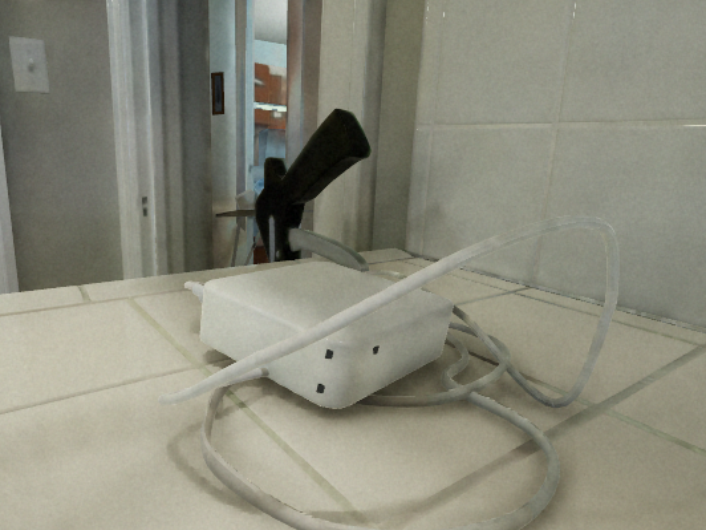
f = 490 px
Input: From the black clamp at [321, 166], how far is point [202, 12]?
Options: 98.2 cm | 57.6 cm
Output: 98.2 cm
Input: I'd like to know which is nearer the camera: the black clamp at [321, 166] or point [485, 383].
Options: point [485, 383] | the black clamp at [321, 166]
Output: point [485, 383]
Input: How much distance separates the camera from point [664, 266]?
Options: 29.1 cm | 15.4 cm | 55.3 cm
Output: 29.1 cm
